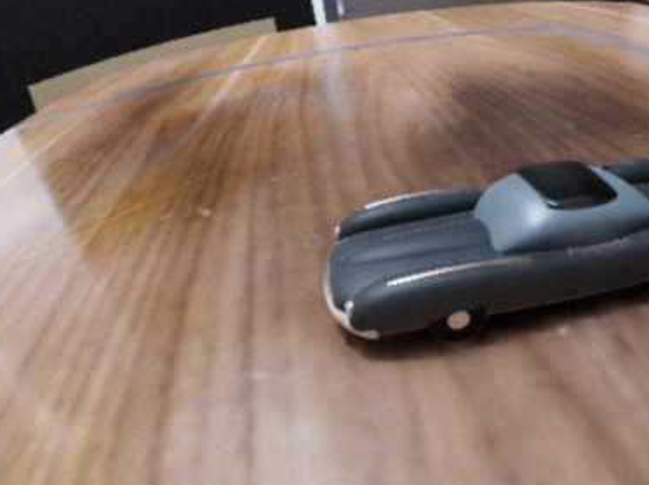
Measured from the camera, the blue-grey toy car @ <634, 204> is 0.073 m away.
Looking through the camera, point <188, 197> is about 0.148 m away.
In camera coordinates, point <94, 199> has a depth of 0.165 m.
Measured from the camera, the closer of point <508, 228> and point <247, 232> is point <508, 228>.
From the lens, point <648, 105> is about 0.159 m away.
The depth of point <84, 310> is 0.103 m.
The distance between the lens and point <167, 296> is 0.102 m.
